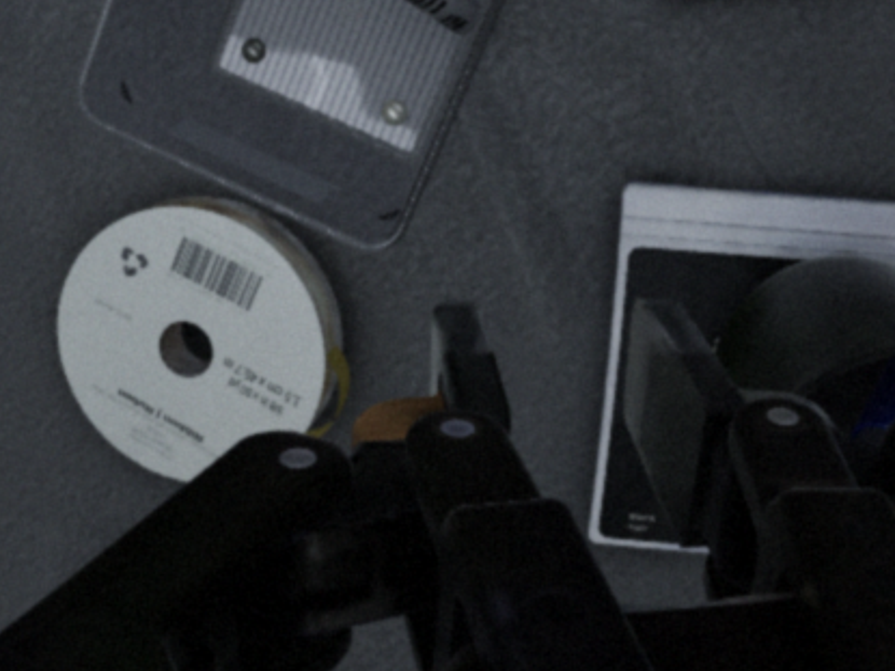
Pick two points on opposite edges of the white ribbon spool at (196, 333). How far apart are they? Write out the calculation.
Physical size ~ 10.2 cm
Edges: (67, 378), (332, 288)
Size in the image = sqrt((332 - 67)**2 + (378 - 288)**2) = 280 px
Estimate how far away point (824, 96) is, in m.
0.326
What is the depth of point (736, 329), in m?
0.304
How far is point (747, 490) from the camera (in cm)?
11.4
